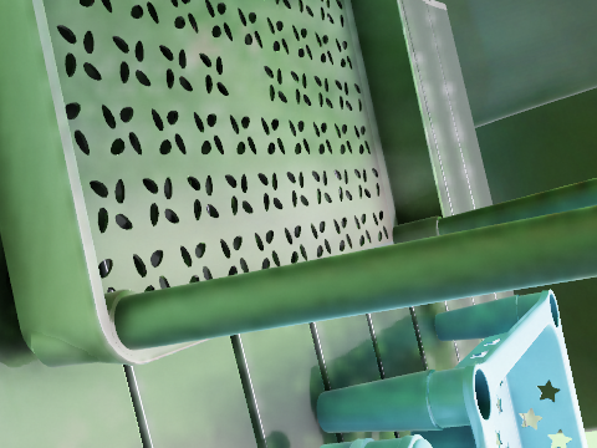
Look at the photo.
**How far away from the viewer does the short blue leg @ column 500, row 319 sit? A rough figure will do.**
47 centimeters

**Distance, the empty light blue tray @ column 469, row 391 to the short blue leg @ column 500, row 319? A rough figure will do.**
17 centimeters

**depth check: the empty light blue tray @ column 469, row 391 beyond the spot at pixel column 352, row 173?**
No

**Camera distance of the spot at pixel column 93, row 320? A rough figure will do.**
19 centimeters

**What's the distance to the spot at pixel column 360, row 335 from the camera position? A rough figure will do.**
40 centimeters

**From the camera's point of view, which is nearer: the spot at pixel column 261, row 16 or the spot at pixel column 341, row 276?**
The spot at pixel column 341, row 276

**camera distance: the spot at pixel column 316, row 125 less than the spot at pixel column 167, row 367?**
No

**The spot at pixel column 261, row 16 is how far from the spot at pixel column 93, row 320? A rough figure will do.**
19 centimeters

